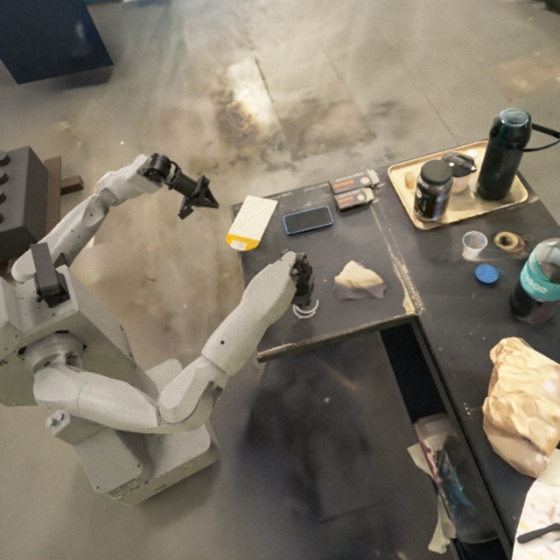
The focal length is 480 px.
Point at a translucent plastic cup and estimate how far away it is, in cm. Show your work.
Location: (472, 243)
Edges: (475, 232), (475, 258)
Size in the image = 258 - 232 = 26 px
Real size ≈ 7.9 cm
Depth = focal length · real size / size in the image = 480 · 7.9 / 26 = 145.8 cm
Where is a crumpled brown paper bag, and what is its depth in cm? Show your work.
Location: (520, 386)
Edges: (521, 338), (521, 473)
Size in the image = 473 - 338 = 135 px
Real size ≈ 31.0 cm
Depth = focal length · real size / size in the image = 480 · 31.0 / 135 = 110.2 cm
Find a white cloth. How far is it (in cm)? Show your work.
Location: (357, 282)
Edges: (335, 281), (382, 278)
Size in the image = √((382 - 335)² + (281 - 278)²) = 47 px
Real size ≈ 14.0 cm
Depth = focal length · real size / size in the image = 480 · 14.0 / 47 = 143.0 cm
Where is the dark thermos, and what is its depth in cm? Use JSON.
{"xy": [496, 164], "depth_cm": 142.4}
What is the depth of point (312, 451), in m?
2.293
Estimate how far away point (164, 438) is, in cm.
217.3
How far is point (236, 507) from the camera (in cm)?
221.2
